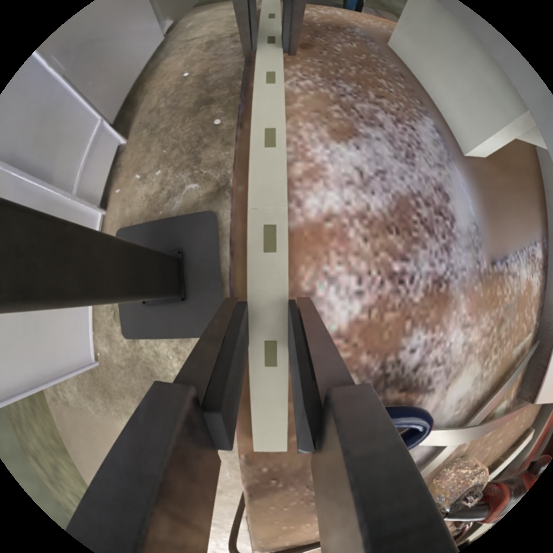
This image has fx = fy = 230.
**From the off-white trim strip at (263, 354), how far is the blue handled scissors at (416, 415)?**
About 0.070 m apart.

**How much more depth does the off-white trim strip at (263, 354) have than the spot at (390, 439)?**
Around 0.052 m, I think.

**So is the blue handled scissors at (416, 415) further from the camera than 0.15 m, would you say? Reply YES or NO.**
NO.

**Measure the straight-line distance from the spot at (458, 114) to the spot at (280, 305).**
Somewhere around 0.139 m.

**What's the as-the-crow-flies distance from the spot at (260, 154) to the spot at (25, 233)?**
0.375 m or so.

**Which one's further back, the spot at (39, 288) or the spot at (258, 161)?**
Probably the spot at (39, 288).

